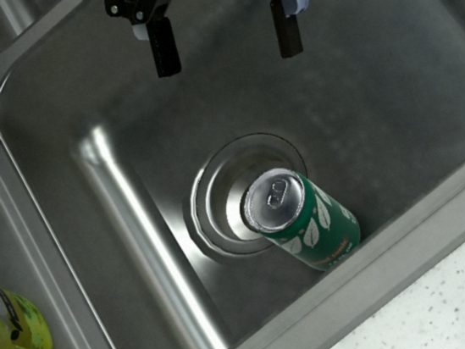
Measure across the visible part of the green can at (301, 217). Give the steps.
True span ≈ 5.6 cm
Endpoints: (280, 247), (322, 190)
Span in the image = √((322 − 280)² + (247 − 190)²) = 71 px
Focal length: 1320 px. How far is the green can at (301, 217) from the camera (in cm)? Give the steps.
Depth = focal length × true span ÷ span in the image = 1320 × 5.6 ÷ 71 = 104.1 cm
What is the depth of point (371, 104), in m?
1.148
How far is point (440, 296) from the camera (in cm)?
93.2
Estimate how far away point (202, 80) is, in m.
1.229
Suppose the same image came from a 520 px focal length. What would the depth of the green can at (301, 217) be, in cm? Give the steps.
Depth = focal length × true span ÷ span in the image = 520 × 5.6 ÷ 71 = 41.0 cm
